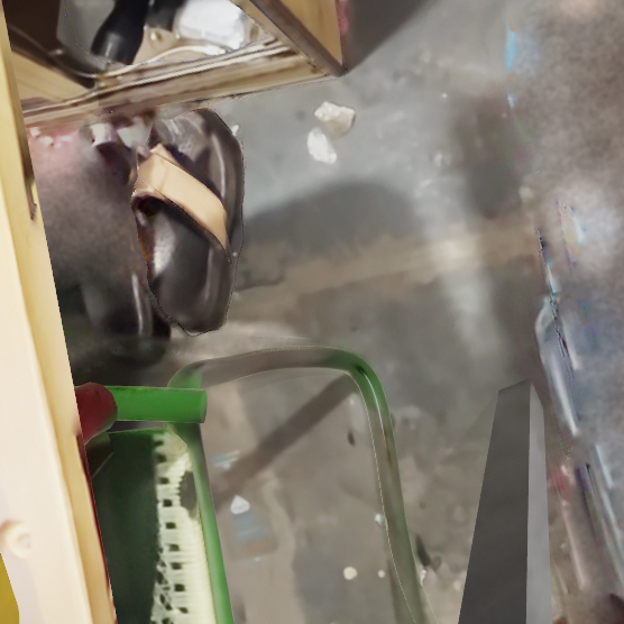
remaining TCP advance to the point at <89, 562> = 21.6 centimetres
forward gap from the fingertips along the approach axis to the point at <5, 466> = 22.5 centimetres
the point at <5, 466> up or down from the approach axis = down
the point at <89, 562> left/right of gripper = left
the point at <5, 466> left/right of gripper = left
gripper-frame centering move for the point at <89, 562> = left: 16.7 centimetres; down: 22.0 centimetres
